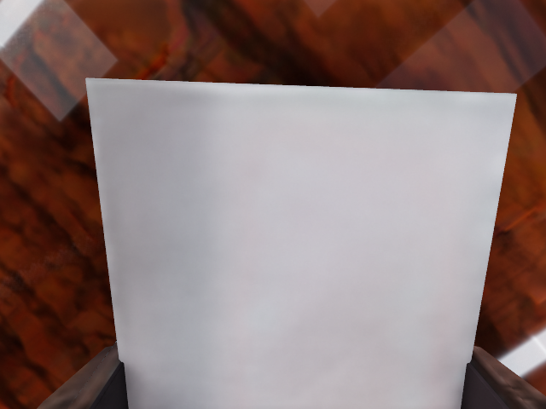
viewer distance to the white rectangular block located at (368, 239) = 8.3 cm.
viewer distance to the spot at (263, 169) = 8.0 cm.
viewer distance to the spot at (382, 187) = 8.1 cm.
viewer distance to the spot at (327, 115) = 7.7 cm.
